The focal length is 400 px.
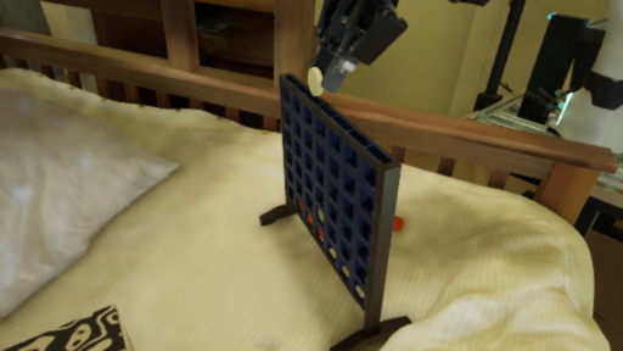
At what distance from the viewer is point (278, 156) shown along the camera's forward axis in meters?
0.790

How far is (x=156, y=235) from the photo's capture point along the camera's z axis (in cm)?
60.5

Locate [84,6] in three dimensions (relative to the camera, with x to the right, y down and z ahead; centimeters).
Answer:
(-54.6, -40.5, 96.1)

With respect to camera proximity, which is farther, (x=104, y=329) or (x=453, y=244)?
(x=453, y=244)

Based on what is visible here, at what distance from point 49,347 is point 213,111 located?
1.427 metres

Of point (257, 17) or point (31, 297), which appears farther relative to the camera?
point (257, 17)

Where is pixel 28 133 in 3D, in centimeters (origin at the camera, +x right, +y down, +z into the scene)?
(-40.2, -6.0, 56.7)

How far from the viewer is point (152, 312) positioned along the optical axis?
49.3 cm

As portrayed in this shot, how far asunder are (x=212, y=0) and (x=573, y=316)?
0.818m

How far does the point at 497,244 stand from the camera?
0.551 meters

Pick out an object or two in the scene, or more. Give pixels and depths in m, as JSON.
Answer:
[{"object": "yellow chip", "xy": [315, 71], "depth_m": 0.445}]

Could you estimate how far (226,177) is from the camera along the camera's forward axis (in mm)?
728

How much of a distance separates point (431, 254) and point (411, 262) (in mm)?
39

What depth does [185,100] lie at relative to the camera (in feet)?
5.293

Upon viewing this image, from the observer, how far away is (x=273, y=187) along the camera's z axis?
72.2 cm

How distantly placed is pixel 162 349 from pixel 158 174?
35.0cm

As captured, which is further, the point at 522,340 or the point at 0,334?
the point at 0,334

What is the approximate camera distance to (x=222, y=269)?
0.556 metres
